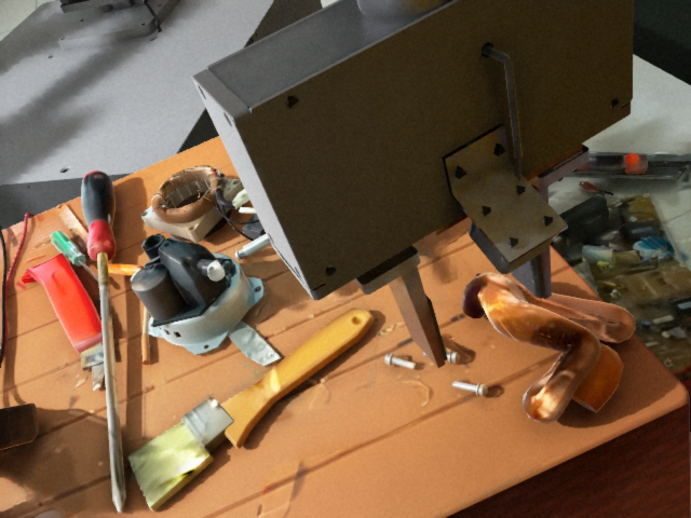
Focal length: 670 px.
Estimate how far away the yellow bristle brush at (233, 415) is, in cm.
40.5
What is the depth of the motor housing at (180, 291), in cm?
46.2
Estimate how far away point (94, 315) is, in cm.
51.3
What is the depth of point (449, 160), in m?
0.246
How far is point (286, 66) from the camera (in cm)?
21.6
